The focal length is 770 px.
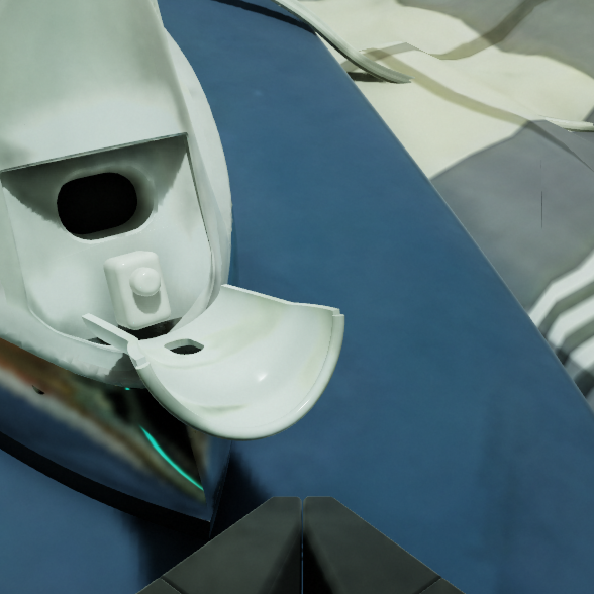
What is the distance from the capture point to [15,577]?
0.133 meters

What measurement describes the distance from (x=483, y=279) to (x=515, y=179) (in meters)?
0.068

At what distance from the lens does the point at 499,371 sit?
0.186 metres

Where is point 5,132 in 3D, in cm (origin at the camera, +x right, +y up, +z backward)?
(-4.6, 2.6, -12.3)

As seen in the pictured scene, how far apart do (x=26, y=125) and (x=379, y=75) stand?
0.219 metres

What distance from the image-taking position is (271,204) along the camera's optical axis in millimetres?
219

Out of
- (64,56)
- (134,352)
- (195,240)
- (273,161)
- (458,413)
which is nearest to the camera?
(134,352)

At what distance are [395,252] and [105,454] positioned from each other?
104 mm

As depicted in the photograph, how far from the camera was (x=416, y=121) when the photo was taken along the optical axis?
298 mm

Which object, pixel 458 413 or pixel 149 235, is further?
pixel 458 413

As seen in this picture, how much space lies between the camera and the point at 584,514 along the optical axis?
161 mm

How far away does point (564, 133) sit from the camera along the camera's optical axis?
296 millimetres

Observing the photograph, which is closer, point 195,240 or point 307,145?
point 195,240

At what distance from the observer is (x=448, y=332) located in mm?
192

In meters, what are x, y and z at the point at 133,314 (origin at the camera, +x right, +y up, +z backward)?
(-0.028, -0.003, -0.132)

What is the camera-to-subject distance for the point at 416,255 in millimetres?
213

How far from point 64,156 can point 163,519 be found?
0.067m
